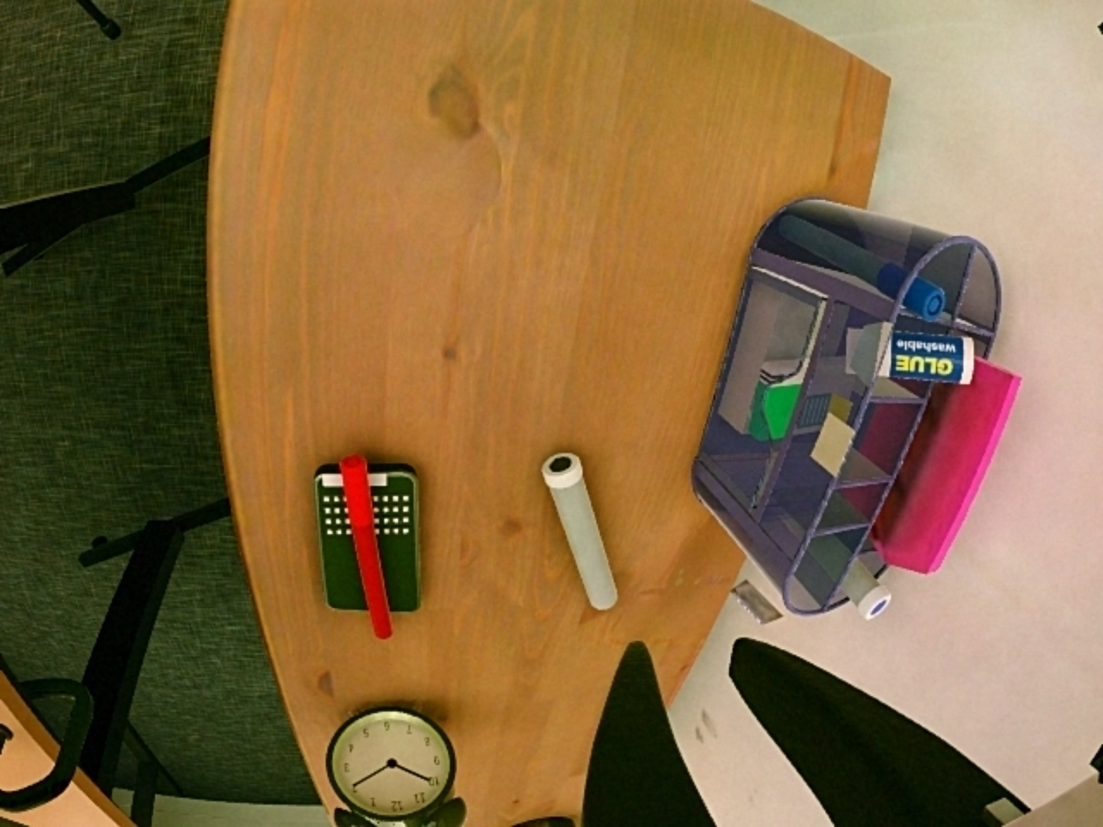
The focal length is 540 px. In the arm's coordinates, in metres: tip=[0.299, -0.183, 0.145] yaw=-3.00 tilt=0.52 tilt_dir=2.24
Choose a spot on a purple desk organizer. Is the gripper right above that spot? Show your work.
Purple desk organizer: pixel (752, 490)
Spot straight below the gripper: (536, 394)
Offset right in the picture ≈ 0.107 m
Offset up in the picture ≈ -0.037 m
Picture right, in the arm's axes = (cos(yaw), sin(yaw)) = (cos(-3.00), sin(-3.00)) = (-0.990, -0.141)
Picture up, in the arm's axes = (-sin(yaw), cos(yaw)) = (0.141, -0.990)
Move = offset right × picture right + offset up × picture up = 0.107 × (-0.990, -0.141) + (-0.037) × (0.141, -0.990) = (-0.111, 0.022) m
Goal = tip + move = (0.299, -0.183) + (-0.111, 0.022) = (0.188, -0.161) m
Distance to move = √((-0.111)² + 0.022²) = 0.113 m
Lined up (within 0.02 m)? 0.113 ≥ 0.02, so no
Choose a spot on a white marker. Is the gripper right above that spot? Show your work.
White marker: pixel (583, 526)
Spot straight below the gripper: (536, 394)
Offset right in the picture ≈ 0.026 m
Offset up in the picture ≈ -0.075 m
Picture right, in the arm's axes = (cos(yaw), sin(yaw)) = (cos(-3.00), sin(-3.00)) = (-0.990, -0.141)
Picture up, in the arm's axes = (-sin(yaw), cos(yaw)) = (0.141, -0.990)
Move = offset right × picture right + offset up × picture up = 0.026 × (-0.990, -0.141) + (-0.075) × (0.141, -0.990) = (-0.036, 0.071) m
Goal = tip + move = (0.299, -0.183) + (-0.036, 0.071) = (0.263, -0.112) m
Distance to move = √((-0.036)² + 0.071²) = 0.080 m
Lined up (within 0.02 m)? 0.080 ≥ 0.02, so no
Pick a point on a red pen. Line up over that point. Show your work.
Red pen: pixel (376, 590)
Spot straight below the gripper: (536, 394)
Offset right in the picture ≈ -0.094 m
Offset up in the picture ≈ -0.103 m
Picture right, in the arm's axes = (cos(yaw), sin(yaw)) = (cos(-3.00), sin(-3.00)) = (-0.990, -0.141)
Picture up, in the arm's axes = (-sin(yaw), cos(yaw)) = (0.141, -0.990)
Move = offset right × picture right + offset up × picture up = -0.094 × (-0.990, -0.141) + (-0.103) × (0.141, -0.990) = (0.079, 0.115) m
Goal = tip + move = (0.299, -0.183) + (0.079, 0.115) = (0.378, -0.068) m
Distance to move = √(0.079² + 0.115²) = 0.140 m
Lined up before the move (within 0.02 m)? 0.140 ≥ 0.02, so no
